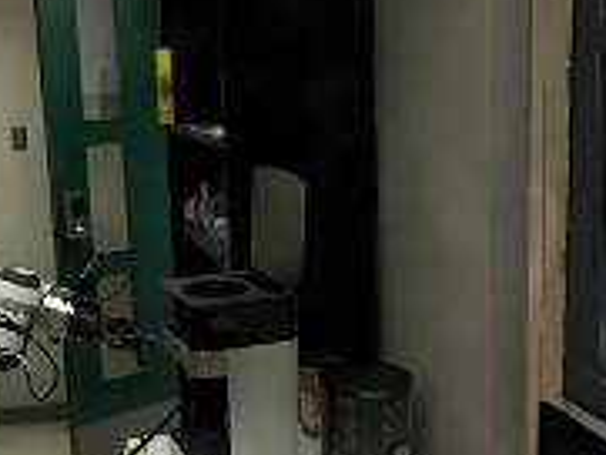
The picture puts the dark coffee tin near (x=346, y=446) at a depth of 5.0 feet.
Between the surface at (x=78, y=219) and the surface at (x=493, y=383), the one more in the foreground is the surface at (x=493, y=383).
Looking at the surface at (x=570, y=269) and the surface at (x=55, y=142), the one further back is the surface at (x=55, y=142).
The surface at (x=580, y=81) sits 4.1 feet from the camera.
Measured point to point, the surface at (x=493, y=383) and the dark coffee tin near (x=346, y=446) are 1.0 feet apart.
